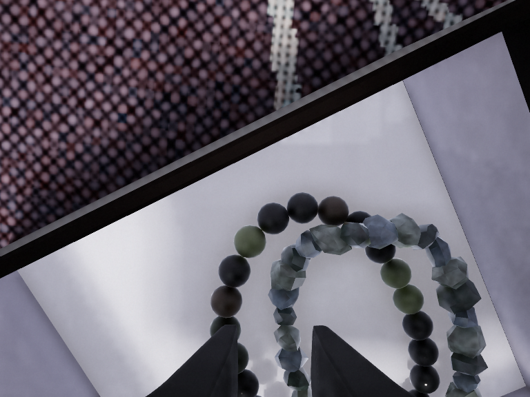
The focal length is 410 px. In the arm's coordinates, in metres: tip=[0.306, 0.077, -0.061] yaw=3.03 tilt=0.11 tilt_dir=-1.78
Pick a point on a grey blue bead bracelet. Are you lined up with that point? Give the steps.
Grey blue bead bracelet: pixel (283, 296)
Going straight down, the gripper lands at: (271, 305)
Offset right in the picture: about 0.002 m
Offset up in the picture: about 0.006 m
Picture right, in the arm's axes = (cos(yaw), sin(yaw)) = (cos(3.03), sin(3.03)) = (-0.994, 0.111)
Picture up, in the arm's axes = (-sin(yaw), cos(yaw)) = (-0.111, -0.994)
Move = offset right * picture right + offset up * picture up = 0.002 * (-0.994, 0.111) + 0.006 * (-0.111, -0.994) = (-0.003, -0.006) m
New position = tip + move = (0.306, 0.077) + (-0.003, -0.006) = (0.303, 0.071) m
Distance to move = sqrt((-0.003)^2 + (-0.006)^2) = 0.007 m
Lined up (within 0.02 m)? 0.007 < 0.02, so yes
